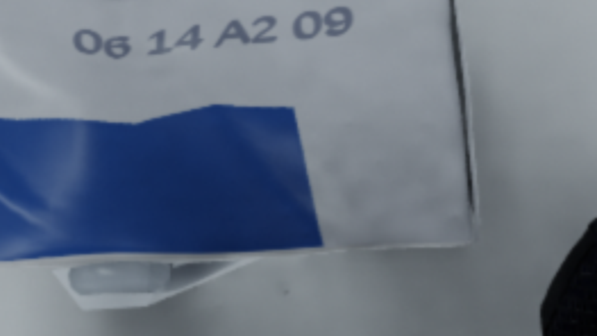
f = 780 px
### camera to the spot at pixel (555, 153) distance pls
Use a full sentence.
The spot at pixel (555, 153) sits 210 mm from the camera.

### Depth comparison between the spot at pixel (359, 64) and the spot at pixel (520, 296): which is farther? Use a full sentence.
Of the spot at pixel (359, 64) and the spot at pixel (520, 296), the one with the larger depth is the spot at pixel (520, 296).

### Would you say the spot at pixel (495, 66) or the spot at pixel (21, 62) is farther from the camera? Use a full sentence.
Of the spot at pixel (495, 66) and the spot at pixel (21, 62), the one with the larger depth is the spot at pixel (495, 66).

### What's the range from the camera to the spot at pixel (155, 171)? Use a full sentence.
The range from the camera to the spot at pixel (155, 171) is 92 mm.

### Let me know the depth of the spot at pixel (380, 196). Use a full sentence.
The spot at pixel (380, 196) sits 95 mm from the camera.

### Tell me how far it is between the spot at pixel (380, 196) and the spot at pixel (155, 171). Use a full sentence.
Taking depth into account, the spot at pixel (380, 196) and the spot at pixel (155, 171) are 27 mm apart.

